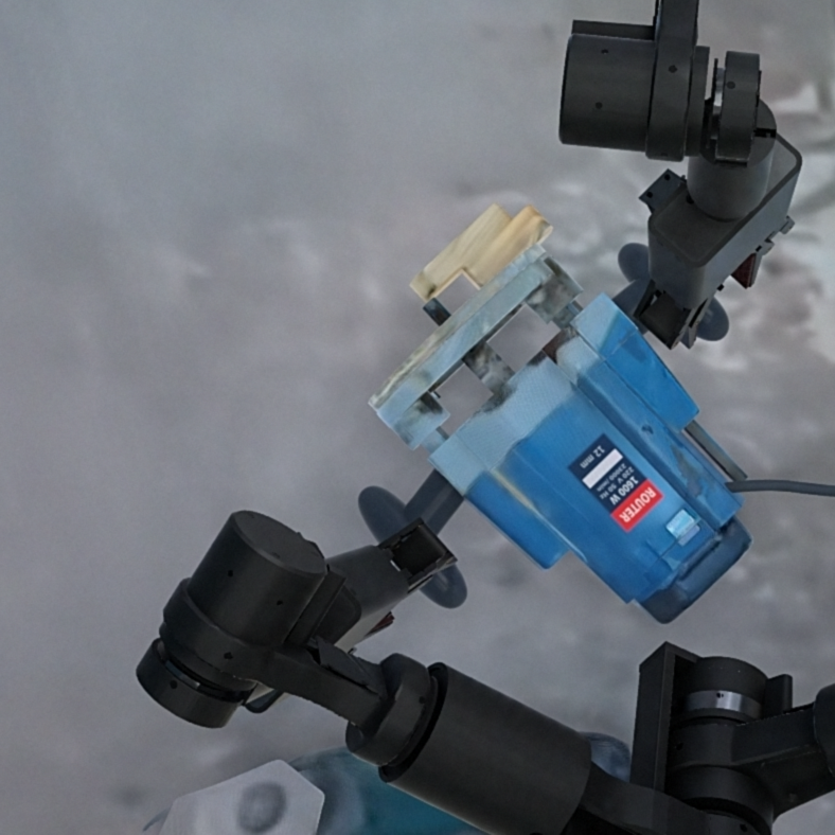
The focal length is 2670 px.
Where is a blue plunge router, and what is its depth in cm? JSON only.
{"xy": [645, 531], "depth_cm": 178.5}
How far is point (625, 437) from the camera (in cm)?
177.7
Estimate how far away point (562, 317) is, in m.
1.822
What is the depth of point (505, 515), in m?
1.808
